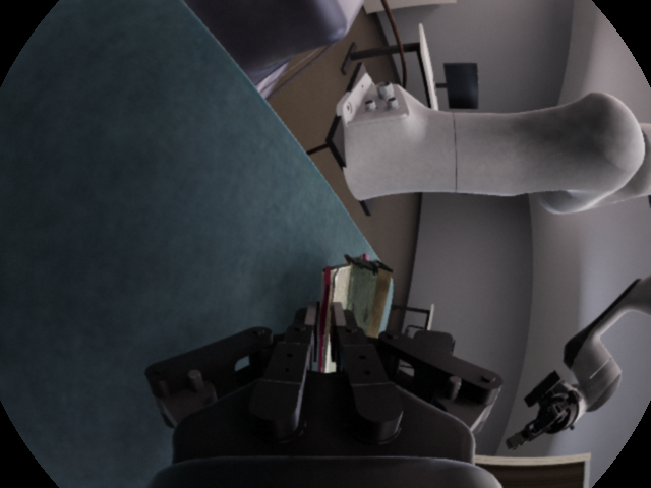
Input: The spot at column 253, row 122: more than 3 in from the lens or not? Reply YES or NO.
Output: YES.
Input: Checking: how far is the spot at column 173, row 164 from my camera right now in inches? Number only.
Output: 4.7
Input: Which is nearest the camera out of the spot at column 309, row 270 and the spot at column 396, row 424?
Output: spot at column 396, row 424
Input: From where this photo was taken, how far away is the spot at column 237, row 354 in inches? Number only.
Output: 3.4
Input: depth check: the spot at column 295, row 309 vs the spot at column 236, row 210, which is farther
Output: spot at column 295, row 309
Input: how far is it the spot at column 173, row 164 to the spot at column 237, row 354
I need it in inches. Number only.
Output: 4.2
